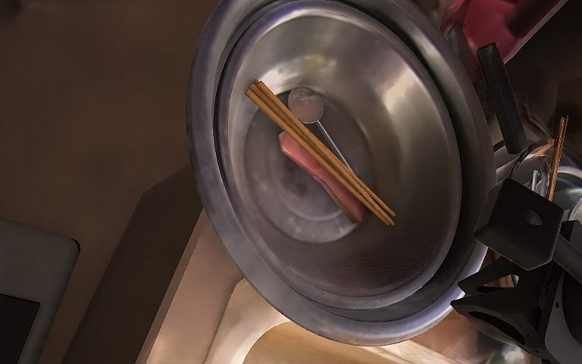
<question>Could you estimate how far the spoon at (308,98) is from the camera? Tell me briefly.</question>
<answer>Close to 52.6 centimeters.</answer>
<question>What's the camera depth reading for the wooden chopsticks at (557,143)? Tell me briefly.</question>
<answer>Approximately 56.1 centimeters.</answer>
<question>Determine whether the wooden chopstick at (270,94) is positioned farther from the camera than the spot at (526,31). Yes or no?</question>
<answer>No</answer>
<question>How much distance separates the camera from the spot at (211,53)? Tell me briefly.</question>
<answer>35.8 centimeters from the camera.</answer>
<question>what depth is the spot at (224,356) at
Answer in a sentence.</question>
<answer>It's about 43.7 centimeters away.</answer>
<question>Please report the distance between the lens and the spot at (396,16). Tell me briefly.</question>
<answer>Estimated at 50.7 centimeters.</answer>
<question>depth of the spot at (52,249)
Answer in a sentence.</question>
<answer>The depth is 91.9 centimeters.</answer>
<question>Can you measure the spoon at (308,98) to the wooden chopstick at (270,94)? Answer in a sentence.</question>
<answer>It comes to 8.6 centimeters.</answer>
